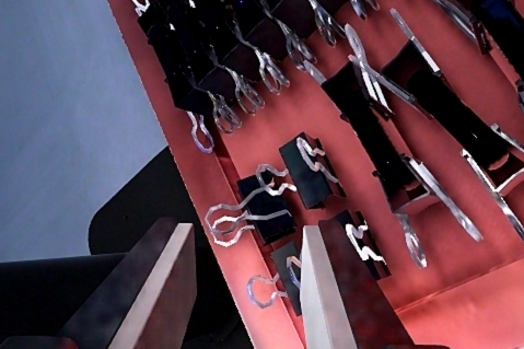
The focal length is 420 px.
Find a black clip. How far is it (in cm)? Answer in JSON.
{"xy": [275, 212], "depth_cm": 19.8}
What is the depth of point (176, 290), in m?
0.071
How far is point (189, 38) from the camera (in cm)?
20.2
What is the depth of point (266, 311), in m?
0.207
